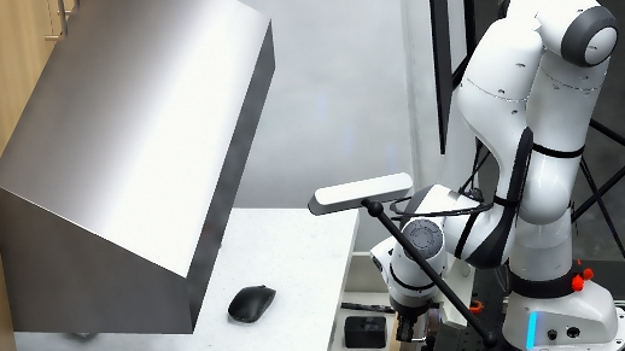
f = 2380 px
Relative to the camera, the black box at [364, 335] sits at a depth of 4.38 metres.
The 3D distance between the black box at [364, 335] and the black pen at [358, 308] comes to 0.13 metres.
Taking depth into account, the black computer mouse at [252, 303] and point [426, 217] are 0.48 metres apart.
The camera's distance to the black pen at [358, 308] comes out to 4.50 metres.
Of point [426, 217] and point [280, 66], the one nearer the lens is point [426, 217].
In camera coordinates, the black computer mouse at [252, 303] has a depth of 4.21 metres.
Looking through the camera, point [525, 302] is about 4.14 metres away.
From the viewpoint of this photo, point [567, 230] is 4.09 metres away.
